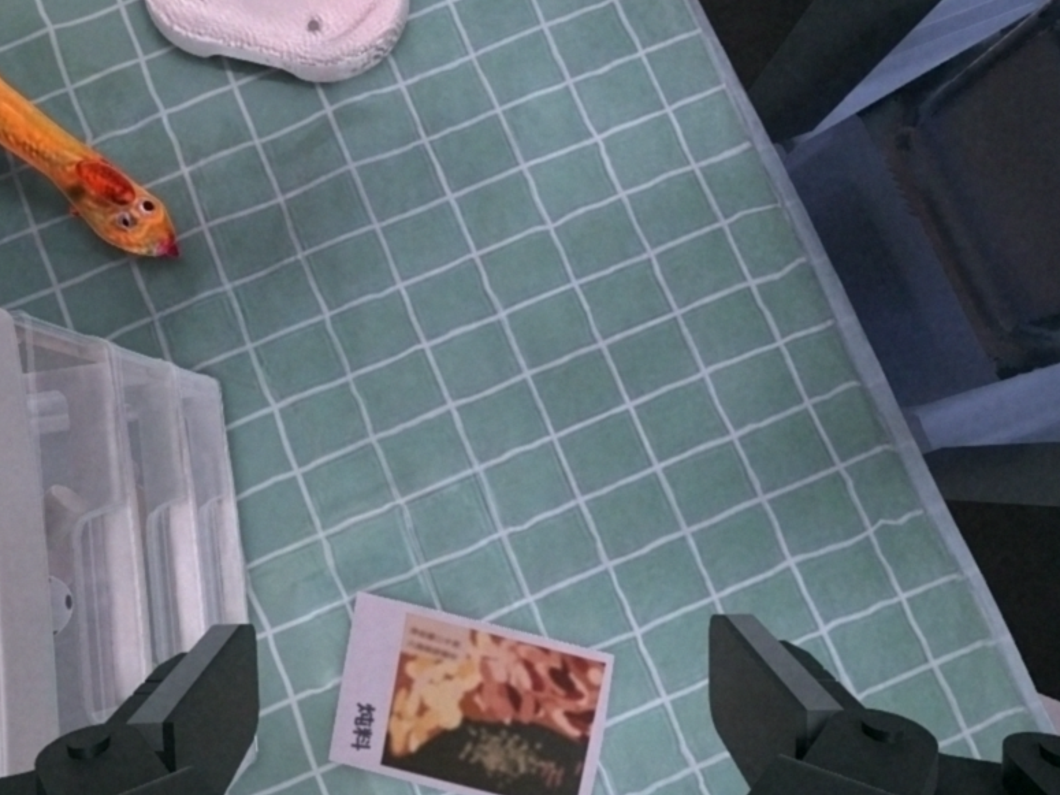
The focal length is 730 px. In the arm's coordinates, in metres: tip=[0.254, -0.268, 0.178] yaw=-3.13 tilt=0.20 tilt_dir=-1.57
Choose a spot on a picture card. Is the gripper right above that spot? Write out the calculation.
Picture card: pixel (514, 734)
Spot straight below the gripper: (479, 534)
Error right in the image ≈ 0.017 m
Error up in the image ≈ -0.107 m
Image right, in the arm's axes = (cos(yaw), sin(yaw)) = (cos(-3.13), sin(-3.13)) = (-1.000, -0.012)
Image up, in the arm's axes = (-sin(yaw), cos(yaw)) = (0.012, -1.000)
Move = error right × image right + error up × image up = 0.017 × (-1.000, -0.012) + (-0.107) × (0.012, -1.000) = (-0.018, 0.107) m
Goal = tip + move = (0.254, -0.268) + (-0.018, 0.107) = (0.236, -0.161) m
Distance to move = √((-0.018)² + 0.107²) = 0.109 m
Lined up (within 0.02 m)? 0.109 ≥ 0.02, so no
